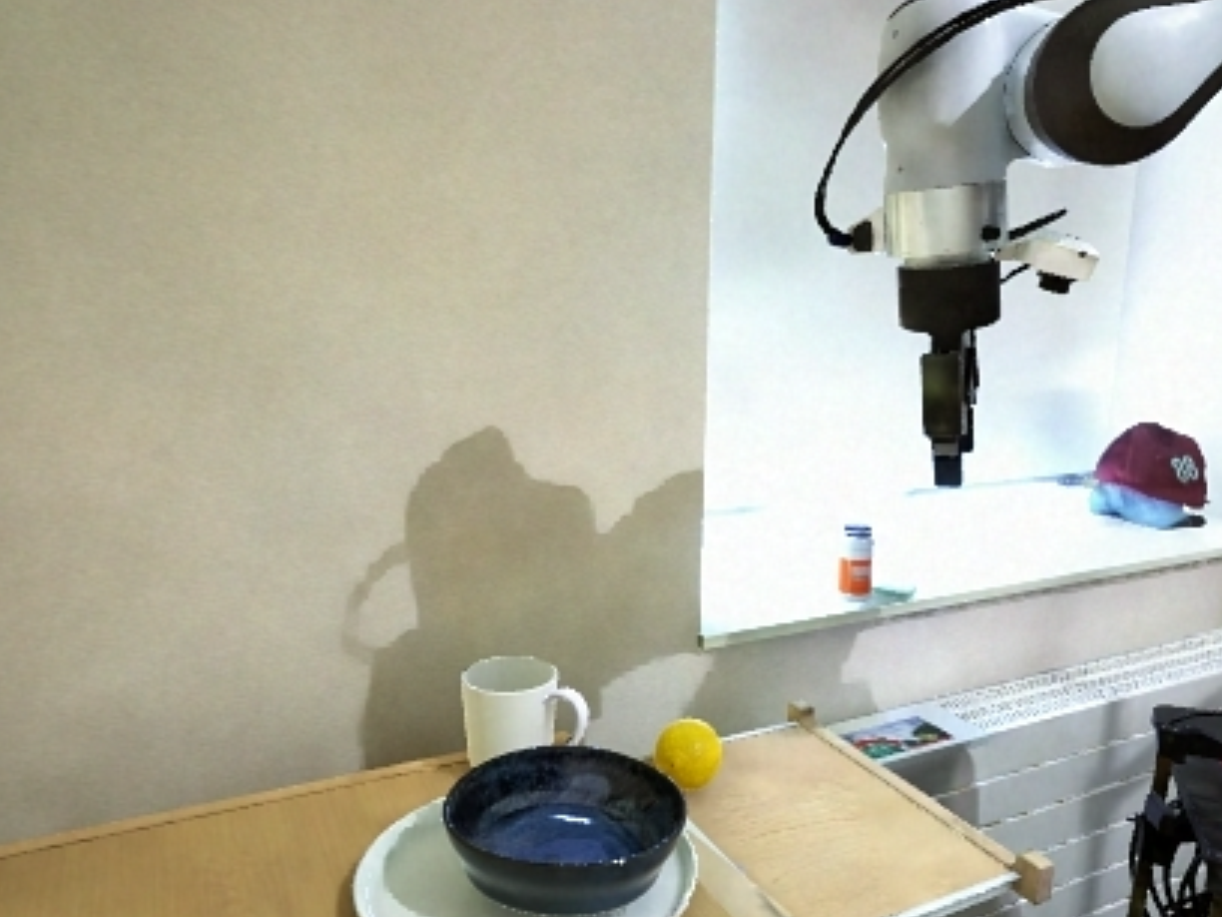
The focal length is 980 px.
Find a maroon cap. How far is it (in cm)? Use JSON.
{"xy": [1157, 454], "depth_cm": 177.4}
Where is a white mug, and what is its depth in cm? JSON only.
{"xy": [516, 705], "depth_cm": 90.4}
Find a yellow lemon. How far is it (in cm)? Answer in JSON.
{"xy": [699, 765], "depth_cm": 97.4}
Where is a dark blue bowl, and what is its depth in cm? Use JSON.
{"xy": [579, 804], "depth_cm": 84.8}
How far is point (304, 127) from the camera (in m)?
0.895
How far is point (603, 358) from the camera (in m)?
1.085
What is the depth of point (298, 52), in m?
0.880
